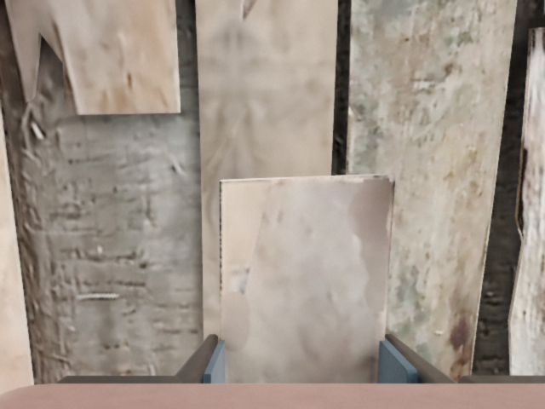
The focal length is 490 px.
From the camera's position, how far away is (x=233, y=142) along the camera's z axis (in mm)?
245

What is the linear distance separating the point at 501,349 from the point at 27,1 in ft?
1.012

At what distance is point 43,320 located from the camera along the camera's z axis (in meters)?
0.270

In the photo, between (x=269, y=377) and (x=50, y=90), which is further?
(x=50, y=90)

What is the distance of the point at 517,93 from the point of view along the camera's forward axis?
0.809 ft

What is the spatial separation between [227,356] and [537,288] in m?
0.173

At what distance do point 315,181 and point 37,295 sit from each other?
0.187m

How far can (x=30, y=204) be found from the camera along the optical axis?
25.5 centimetres

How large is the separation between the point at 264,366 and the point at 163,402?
102mm

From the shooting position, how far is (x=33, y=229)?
25.8 centimetres

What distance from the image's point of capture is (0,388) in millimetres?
271

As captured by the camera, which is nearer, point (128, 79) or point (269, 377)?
point (269, 377)

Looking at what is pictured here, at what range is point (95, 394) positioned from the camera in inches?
3.35

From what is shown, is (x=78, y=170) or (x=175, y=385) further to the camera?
(x=78, y=170)

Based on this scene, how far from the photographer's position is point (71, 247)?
261mm

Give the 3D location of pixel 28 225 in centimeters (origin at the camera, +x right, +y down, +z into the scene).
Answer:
(-12.9, 1.1, 25.7)

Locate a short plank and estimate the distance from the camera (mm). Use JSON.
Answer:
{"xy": [322, 282], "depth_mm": 169}

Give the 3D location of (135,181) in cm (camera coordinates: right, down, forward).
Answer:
(-7.1, -1.2, 25.3)
